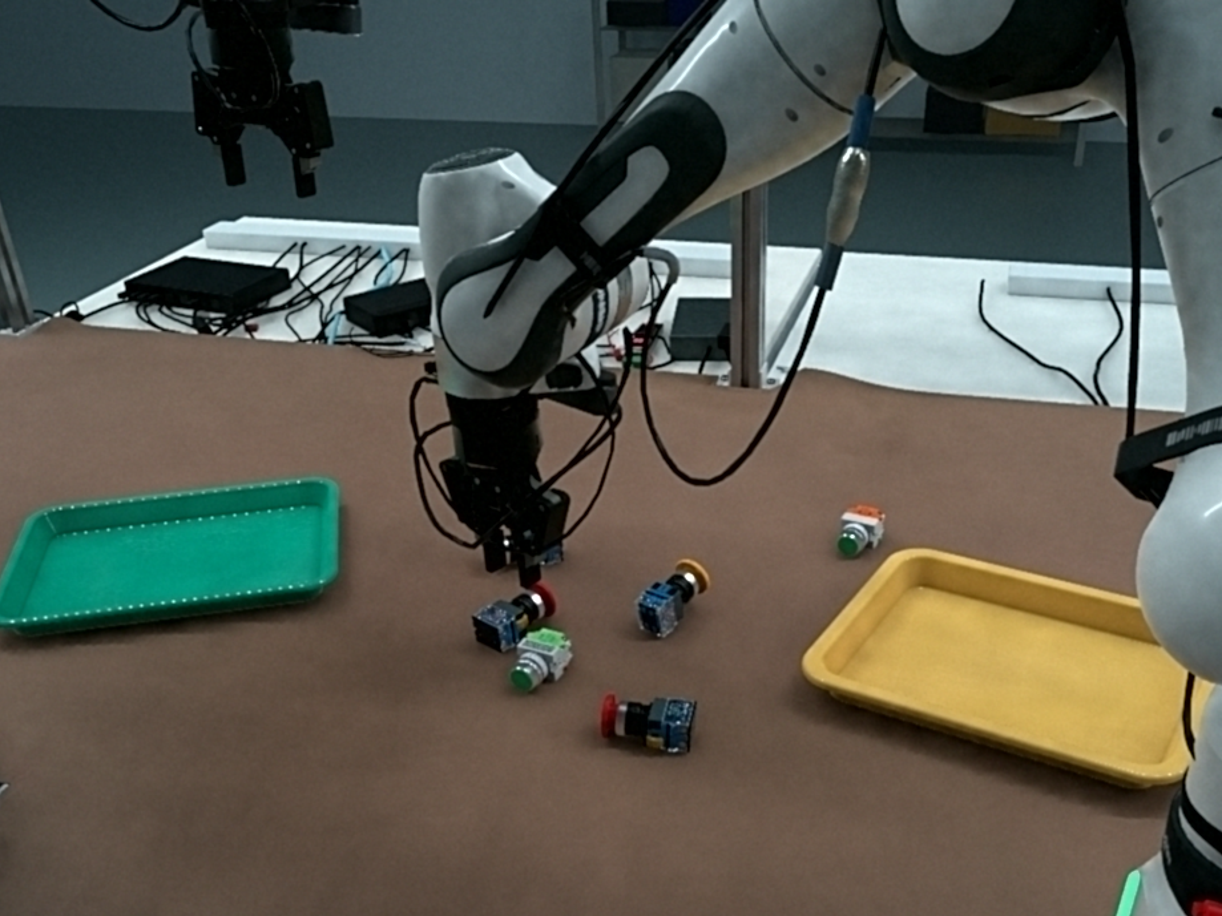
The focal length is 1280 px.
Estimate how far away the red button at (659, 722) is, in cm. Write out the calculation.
True size ≈ 7.9 cm
Opposite edges: (601, 718), (695, 726)
Size in pixels = √((695 - 601)² + (726 - 718)²) = 94 px
Distance from the camera = focal length × true size / size in pixels = 1280 × 7.9 / 94 = 107.6 cm
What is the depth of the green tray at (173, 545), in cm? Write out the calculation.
True size ≈ 33.3 cm
Opposite edges: (1, 576), (337, 533)
Size in pixels = √((337 - 1)² + (576 - 533)²) = 339 px
Distance from the camera = focal length × true size / size in pixels = 1280 × 33.3 / 339 = 125.7 cm
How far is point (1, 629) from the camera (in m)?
1.265
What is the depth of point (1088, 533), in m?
1.382
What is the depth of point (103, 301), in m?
2.127
